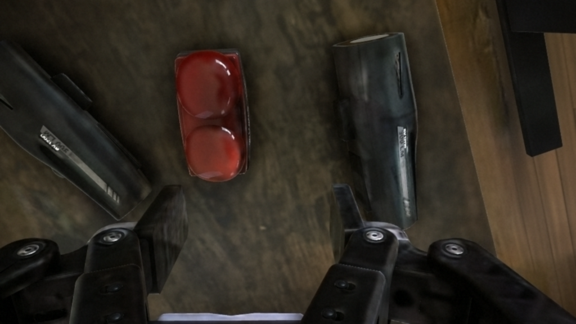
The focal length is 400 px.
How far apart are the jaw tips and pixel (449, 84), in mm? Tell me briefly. Straight-line range from the fingertips to pixel (449, 84): 133 mm.
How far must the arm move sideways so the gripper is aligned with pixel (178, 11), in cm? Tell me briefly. The TCP must translate sideways to align with pixel (178, 11), by 4.6 cm to the left.
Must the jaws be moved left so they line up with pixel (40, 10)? yes
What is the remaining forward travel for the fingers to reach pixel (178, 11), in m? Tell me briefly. The approach depth from the fingertips to pixel (178, 11) is about 0.079 m.
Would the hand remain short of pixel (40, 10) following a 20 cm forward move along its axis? no
